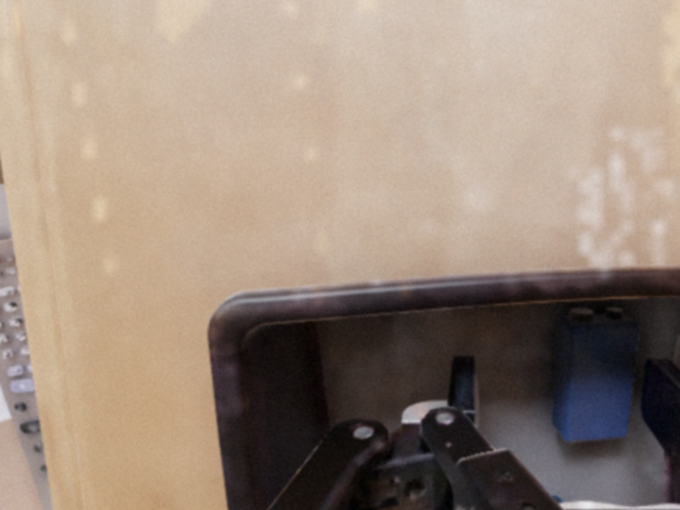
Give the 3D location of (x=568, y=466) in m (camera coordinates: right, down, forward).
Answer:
(0.092, 0.086, 0.178)

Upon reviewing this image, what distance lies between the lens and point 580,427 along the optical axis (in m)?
0.160

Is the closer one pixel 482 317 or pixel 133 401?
pixel 482 317

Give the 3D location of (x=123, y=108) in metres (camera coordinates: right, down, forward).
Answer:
(-0.061, -0.043, 0.178)

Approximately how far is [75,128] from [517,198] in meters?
0.140

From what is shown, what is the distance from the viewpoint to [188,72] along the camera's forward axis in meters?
0.173

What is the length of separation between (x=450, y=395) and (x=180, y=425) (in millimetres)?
111

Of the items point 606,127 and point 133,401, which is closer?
point 606,127

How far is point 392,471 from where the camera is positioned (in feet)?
0.356

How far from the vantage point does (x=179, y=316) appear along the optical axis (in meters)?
0.189

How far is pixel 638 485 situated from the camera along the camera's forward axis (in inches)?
6.90

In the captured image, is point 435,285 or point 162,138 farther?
point 162,138

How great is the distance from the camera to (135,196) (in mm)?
183

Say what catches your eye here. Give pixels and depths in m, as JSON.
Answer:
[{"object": "block battery", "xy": [589, 354], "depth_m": 0.155}]

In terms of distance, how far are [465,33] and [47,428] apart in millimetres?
198

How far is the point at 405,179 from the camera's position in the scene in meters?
0.169

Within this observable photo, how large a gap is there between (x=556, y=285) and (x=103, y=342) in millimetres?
154

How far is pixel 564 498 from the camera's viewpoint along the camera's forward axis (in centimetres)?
18.1
